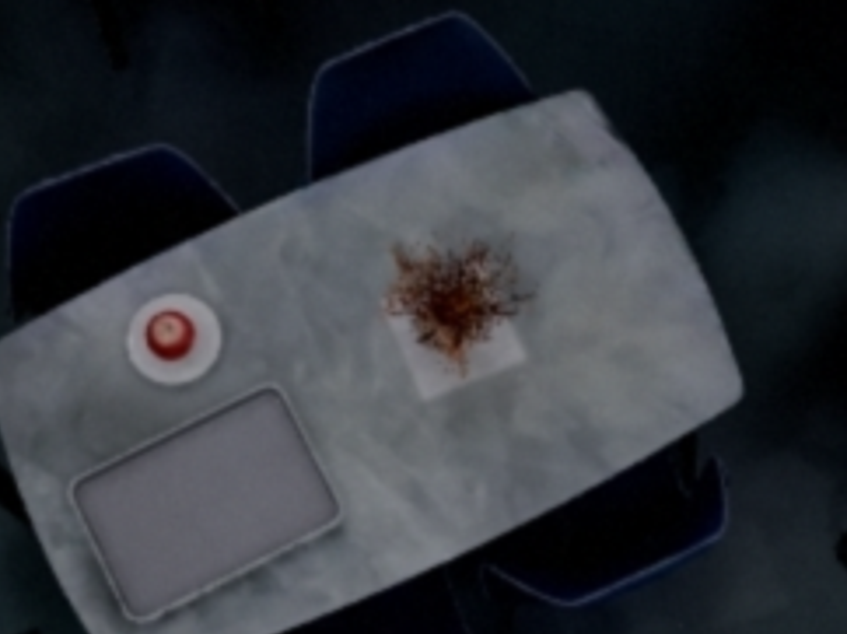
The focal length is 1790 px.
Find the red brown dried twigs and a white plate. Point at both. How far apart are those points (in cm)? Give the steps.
Red brown dried twigs: at (442, 306), depth ~ 295.0 cm
White plate: at (148, 359), depth ~ 302.4 cm
Offset in the image plane ~ 50.7 cm
Depth offset = 302.4 - 295.0 = 7.4 cm
Straight-line distance = sqrt(offset in the image plane**2 + depth offset**2) = sqrt(50.7**2 + 7.4**2) = 51.2 cm
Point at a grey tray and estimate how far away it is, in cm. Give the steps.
Location: (169, 502)
Edges: (98, 556), (314, 448)
Span in the image = sqrt((314 - 98)**2 + (556 - 448)**2) = 241 px
Real span ~ 39.4 cm
Depth = focal length * real span / span in the image = 1790 * 39.4 / 241 = 292.6 cm
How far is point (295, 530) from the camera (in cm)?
294.9
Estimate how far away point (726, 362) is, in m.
3.061
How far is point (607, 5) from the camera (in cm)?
401.3
